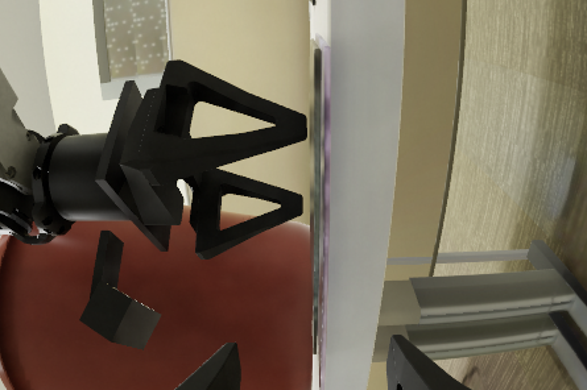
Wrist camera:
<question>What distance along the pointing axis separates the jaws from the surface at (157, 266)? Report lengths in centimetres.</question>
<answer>16.9</answer>
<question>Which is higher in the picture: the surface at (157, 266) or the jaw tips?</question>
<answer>the surface at (157, 266)</answer>
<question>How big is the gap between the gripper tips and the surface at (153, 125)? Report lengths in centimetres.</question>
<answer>12.0</answer>
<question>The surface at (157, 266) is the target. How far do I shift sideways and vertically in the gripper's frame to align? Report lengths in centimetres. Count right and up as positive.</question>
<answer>[-12.7, -7.4]</answer>
